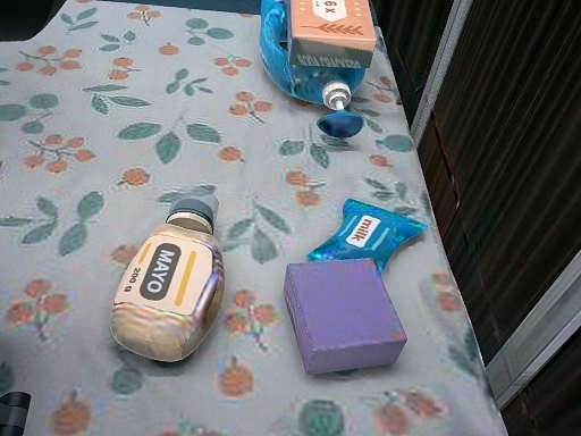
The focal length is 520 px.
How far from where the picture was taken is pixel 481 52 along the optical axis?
81.7 cm

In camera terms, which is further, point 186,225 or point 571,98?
point 571,98

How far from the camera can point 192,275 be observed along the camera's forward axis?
41.1cm

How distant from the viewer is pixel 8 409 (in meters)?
0.250

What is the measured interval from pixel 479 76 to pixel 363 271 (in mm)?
534

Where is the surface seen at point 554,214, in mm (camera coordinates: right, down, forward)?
(317, -5, 631)

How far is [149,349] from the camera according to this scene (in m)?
0.379

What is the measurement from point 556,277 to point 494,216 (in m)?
0.168

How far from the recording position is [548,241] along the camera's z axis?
64.2cm

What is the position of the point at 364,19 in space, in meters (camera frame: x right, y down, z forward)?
(0.085, -0.226, 0.599)

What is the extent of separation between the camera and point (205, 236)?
0.442 m

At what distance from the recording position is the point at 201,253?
426 mm

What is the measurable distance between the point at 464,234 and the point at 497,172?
14.1cm

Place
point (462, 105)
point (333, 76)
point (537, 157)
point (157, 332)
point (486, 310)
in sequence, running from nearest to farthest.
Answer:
point (157, 332), point (333, 76), point (537, 157), point (486, 310), point (462, 105)

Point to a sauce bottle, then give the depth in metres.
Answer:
[160, 324], 0.380 metres

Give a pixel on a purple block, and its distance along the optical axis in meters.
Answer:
(353,317), 0.398 meters

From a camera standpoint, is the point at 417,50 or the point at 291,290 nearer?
the point at 291,290

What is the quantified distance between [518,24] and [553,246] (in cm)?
31.2

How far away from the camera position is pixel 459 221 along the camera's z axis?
895 millimetres
